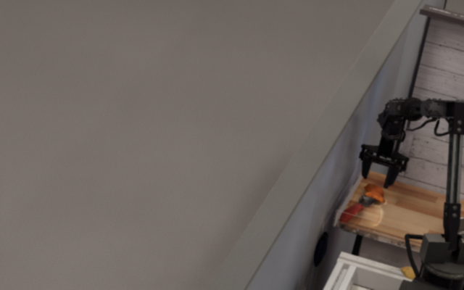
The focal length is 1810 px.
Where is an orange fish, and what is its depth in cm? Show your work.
Position in the image: (375, 189)
Edge pixels: (363, 187), (383, 195)
Size in the image = sqrt((383 - 363)**2 + (195 - 187)**2) = 22 px
Real size ~ 4.6 cm
Distance from the camera = focal length * real size / size in the image = 1810 * 4.6 / 22 = 378.5 cm
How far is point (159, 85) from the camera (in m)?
5.345
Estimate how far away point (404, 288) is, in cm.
344.3
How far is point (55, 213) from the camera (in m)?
4.566
